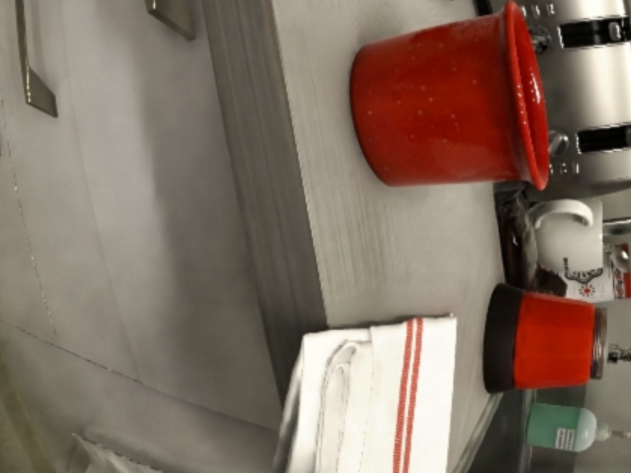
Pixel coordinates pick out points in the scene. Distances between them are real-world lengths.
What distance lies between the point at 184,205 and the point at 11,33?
334 millimetres

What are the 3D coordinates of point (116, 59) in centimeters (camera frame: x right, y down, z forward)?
(-13.4, -12.1, 27.2)

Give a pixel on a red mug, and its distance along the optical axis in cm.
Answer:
[431,85], 18.0 cm

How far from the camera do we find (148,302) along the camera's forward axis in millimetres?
320

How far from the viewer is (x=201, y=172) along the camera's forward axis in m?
0.25

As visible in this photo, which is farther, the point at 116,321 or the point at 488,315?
the point at 488,315

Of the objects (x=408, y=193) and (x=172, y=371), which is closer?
(x=408, y=193)

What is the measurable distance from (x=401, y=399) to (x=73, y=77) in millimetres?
331

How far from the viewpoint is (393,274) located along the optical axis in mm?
240

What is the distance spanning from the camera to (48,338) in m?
0.50

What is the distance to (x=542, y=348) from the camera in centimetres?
37.6

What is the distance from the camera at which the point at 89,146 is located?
31.6 centimetres

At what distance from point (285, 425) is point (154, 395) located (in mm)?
239

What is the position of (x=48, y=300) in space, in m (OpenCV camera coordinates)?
(-0.309, 0.073, 0.460)

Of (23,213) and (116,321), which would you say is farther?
(23,213)

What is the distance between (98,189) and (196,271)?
0.391ft

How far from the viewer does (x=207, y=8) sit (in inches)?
7.09

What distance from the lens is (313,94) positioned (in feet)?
0.60
